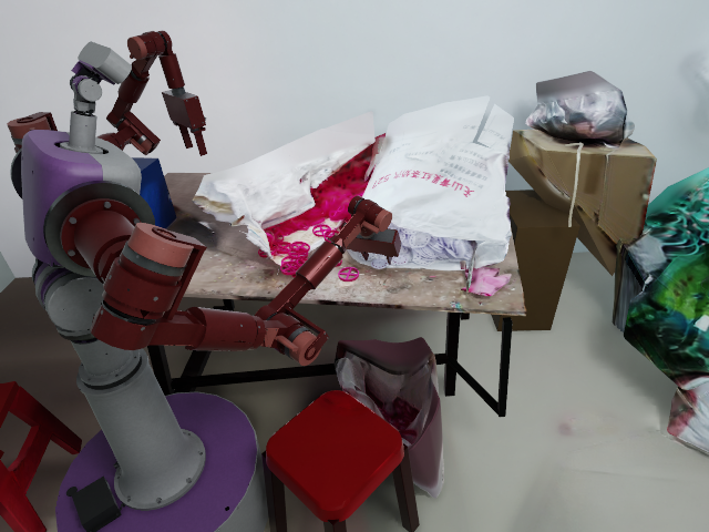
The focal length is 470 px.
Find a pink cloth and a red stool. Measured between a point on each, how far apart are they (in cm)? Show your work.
Pink cloth: pixel (483, 280), depth: about 132.9 cm
Red stool: pixel (342, 441), depth: about 124.0 cm
Offset across the image: about 57.8 cm
Depth offset = 132.9 - 124.0 = 8.9 cm
Total distance = sqrt(offset across the image^2 + depth offset^2) = sqrt(57.8^2 + 8.9^2) = 58.5 cm
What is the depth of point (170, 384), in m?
1.735
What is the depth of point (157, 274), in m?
0.653
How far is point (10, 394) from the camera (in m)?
1.504
